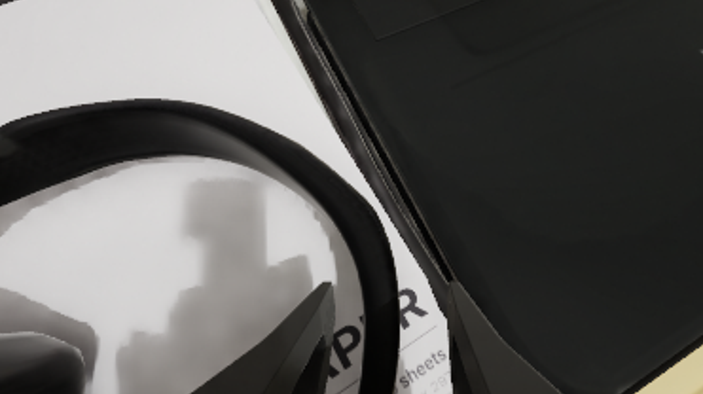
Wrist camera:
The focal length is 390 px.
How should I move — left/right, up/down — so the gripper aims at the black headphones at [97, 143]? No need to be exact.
12 cm left and 3 cm up, roughly.
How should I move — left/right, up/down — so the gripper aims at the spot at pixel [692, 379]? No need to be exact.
23 cm right and 19 cm down, roughly.
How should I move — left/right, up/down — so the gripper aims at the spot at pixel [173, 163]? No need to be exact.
11 cm left and 1 cm up, roughly.
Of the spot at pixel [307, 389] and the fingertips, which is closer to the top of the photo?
The fingertips are closer to the top edge than the spot at pixel [307, 389].
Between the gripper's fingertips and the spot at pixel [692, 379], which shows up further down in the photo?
In the photo, the spot at pixel [692, 379] appears further down.
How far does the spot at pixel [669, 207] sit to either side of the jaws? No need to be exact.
Estimate: 14 cm right.
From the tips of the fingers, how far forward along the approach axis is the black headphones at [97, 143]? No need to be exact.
5 cm or so.
